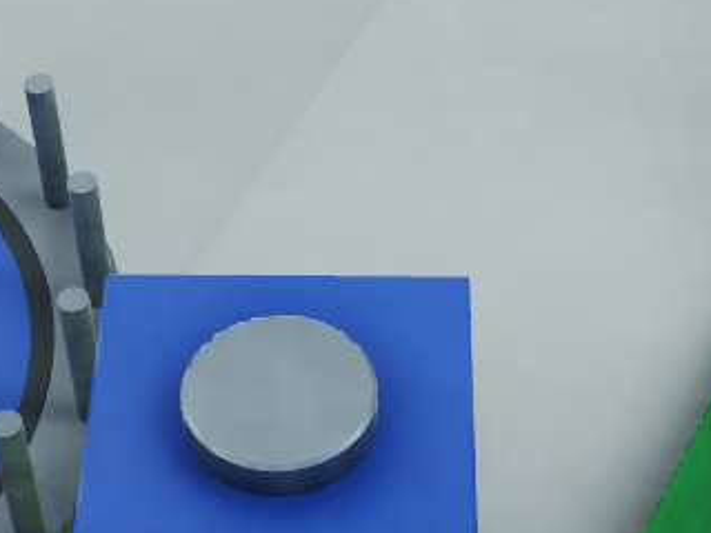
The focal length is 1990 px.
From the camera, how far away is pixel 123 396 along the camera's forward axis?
124mm

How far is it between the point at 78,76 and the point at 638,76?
0.340 feet

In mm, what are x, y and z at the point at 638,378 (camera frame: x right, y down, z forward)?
(46, 18, 322)

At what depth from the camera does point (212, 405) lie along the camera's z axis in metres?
0.12

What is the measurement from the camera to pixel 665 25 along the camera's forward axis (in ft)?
1.24

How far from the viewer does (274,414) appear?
120 mm

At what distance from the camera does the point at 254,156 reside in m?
0.36

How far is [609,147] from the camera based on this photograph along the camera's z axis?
0.36m

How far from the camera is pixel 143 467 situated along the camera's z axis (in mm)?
121

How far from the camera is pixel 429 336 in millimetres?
127

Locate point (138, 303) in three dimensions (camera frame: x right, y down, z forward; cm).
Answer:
(-1.4, 0.2, 12.9)

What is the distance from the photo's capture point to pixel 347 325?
0.420 feet

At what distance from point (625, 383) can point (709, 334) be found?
1.8cm

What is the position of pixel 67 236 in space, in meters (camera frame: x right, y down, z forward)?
(-0.025, -0.003, 0.172)
